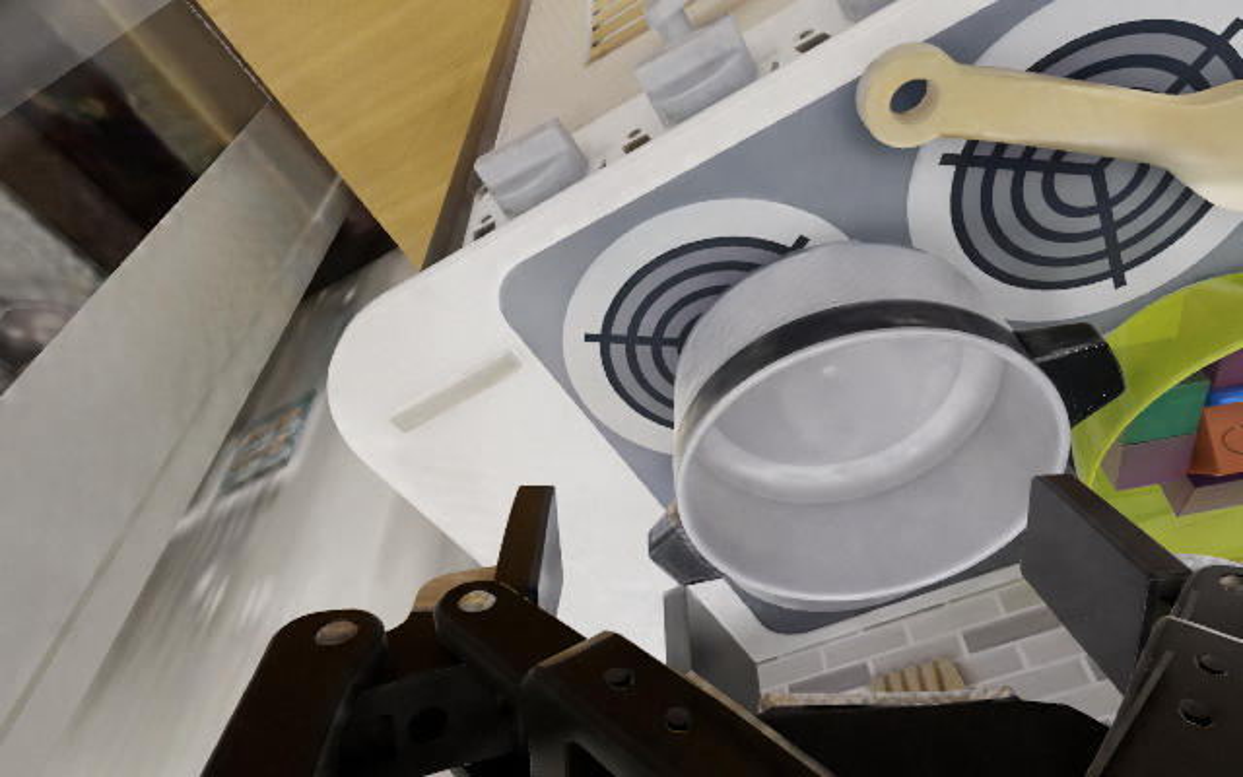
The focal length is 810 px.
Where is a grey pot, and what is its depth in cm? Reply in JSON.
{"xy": [851, 451], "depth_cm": 33.4}
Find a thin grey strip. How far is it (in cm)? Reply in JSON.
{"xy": [432, 401], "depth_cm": 31.1}
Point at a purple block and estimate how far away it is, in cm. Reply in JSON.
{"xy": [1119, 465], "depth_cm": 30.4}
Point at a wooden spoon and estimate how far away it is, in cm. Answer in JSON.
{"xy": [1203, 119], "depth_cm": 23.6}
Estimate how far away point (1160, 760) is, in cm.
7.3
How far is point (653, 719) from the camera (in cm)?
8.0
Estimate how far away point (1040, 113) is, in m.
0.234
